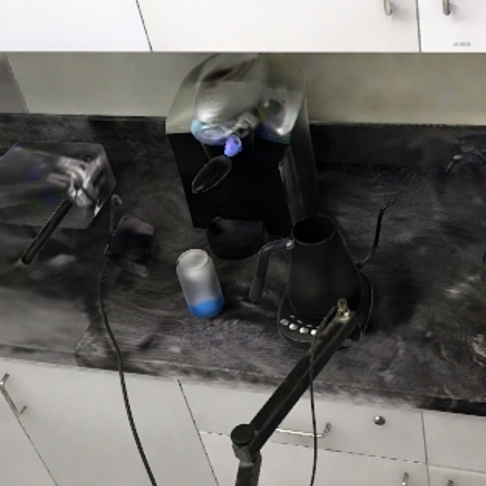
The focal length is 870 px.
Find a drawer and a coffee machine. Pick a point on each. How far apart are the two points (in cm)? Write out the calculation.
Drawer: at (392, 437), depth ≈ 151.0 cm
Coffee machine: at (253, 171), depth ≈ 165.4 cm
Gap across the image ≈ 53.6 cm
Depth gap = 165.4 - 151.0 = 14.4 cm
Total distance = sqrt(gap across the image^2 + depth gap^2) = sqrt(53.6^2 + 14.4^2) = 55.5 cm
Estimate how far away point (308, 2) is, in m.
1.310
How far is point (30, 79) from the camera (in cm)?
200.3
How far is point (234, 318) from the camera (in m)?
1.588
